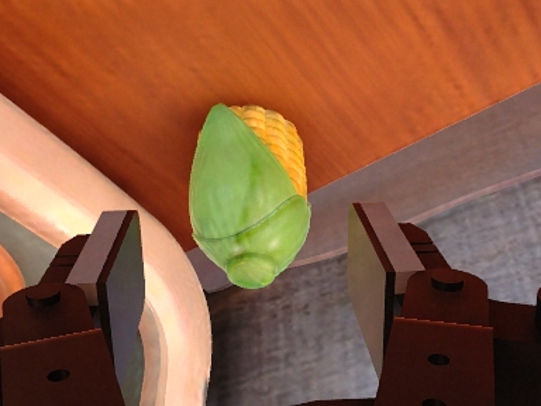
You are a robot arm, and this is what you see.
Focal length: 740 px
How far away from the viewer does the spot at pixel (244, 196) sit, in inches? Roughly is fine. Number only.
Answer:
8
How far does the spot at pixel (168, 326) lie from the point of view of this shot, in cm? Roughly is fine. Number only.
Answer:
24
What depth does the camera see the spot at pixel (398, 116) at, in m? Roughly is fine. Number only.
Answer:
0.22
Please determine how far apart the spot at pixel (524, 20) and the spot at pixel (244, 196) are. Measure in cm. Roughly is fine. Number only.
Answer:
9
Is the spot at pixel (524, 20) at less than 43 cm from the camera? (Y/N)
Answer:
Y
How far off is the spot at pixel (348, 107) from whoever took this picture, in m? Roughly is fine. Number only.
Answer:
0.22
